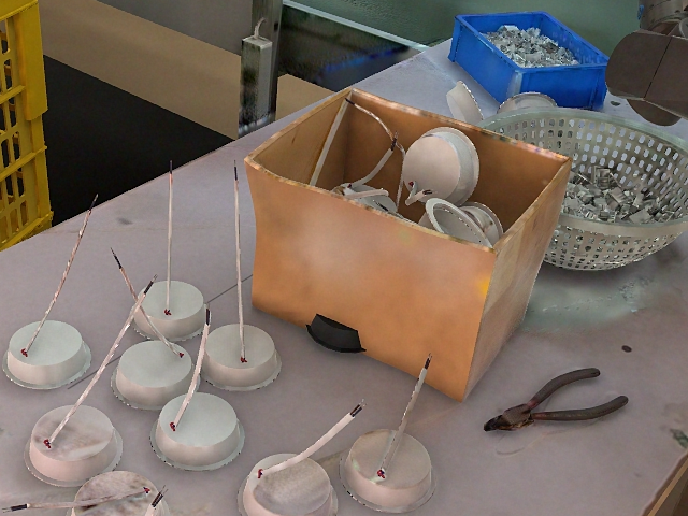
depth of the pale green basket seen at (685, 221) 34.8 inches
Quick one: depth of the lamp housing seen at (381, 461)? 27.6 inches
Which is nearer in depth, the spot at (110, 167) or the spot at (339, 270)? the spot at (339, 270)
How far away from the viewer does the spot at (14, 400) sit? 29.0 inches
What's farther from the viewpoint: the spot at (513, 56) or the spot at (425, 292)? the spot at (513, 56)
What depth does the camera see the spot at (294, 454) at? 27.4 inches
Is the spot at (96, 431) out past 60 inches from the camera? no
